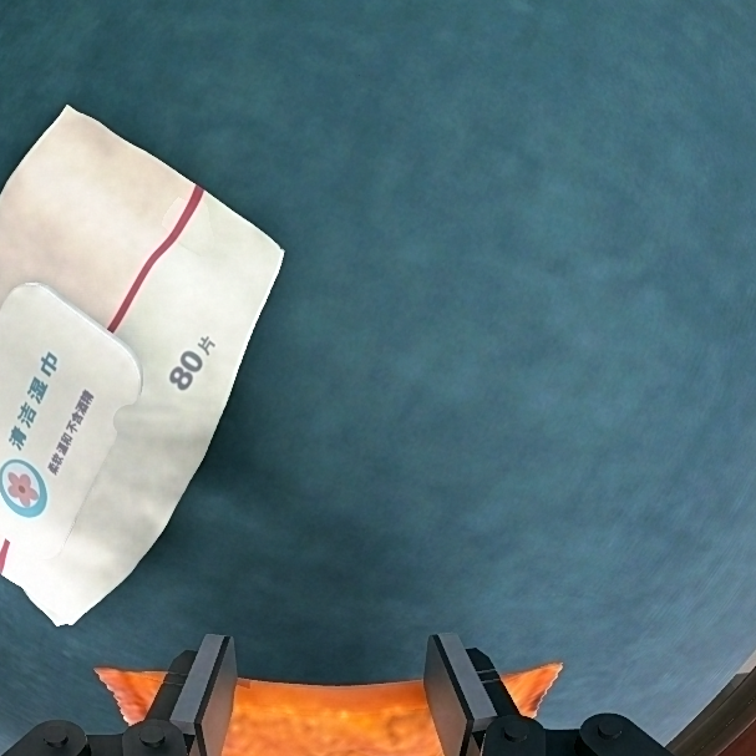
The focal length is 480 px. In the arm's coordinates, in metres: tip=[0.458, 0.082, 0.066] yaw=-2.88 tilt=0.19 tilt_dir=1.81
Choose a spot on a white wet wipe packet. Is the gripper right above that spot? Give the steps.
White wet wipe packet: at (84, 361)
Going straight down, the gripper lands at: (329, 549)
Error right in the image ≈ -0.070 m
Error up in the image ≈ 0.077 m
Image right, in the arm's axes = (cos(yaw), sin(yaw)) = (cos(-2.88), sin(-2.88)) = (-0.966, -0.259)
Image up, in the arm's axes = (-sin(yaw), cos(yaw)) = (0.259, -0.966)
Move = error right × image right + error up × image up = -0.070 × (-0.966, -0.259) + 0.077 × (0.259, -0.966) = (0.088, -0.056) m
Goal = tip + move = (0.458, 0.082) + (0.088, -0.056) = (0.546, 0.026) m
Distance to move = √(0.088² + (-0.056)²) = 0.104 m
Lined up (within 0.02 m)? 0.104 ≥ 0.02, so no
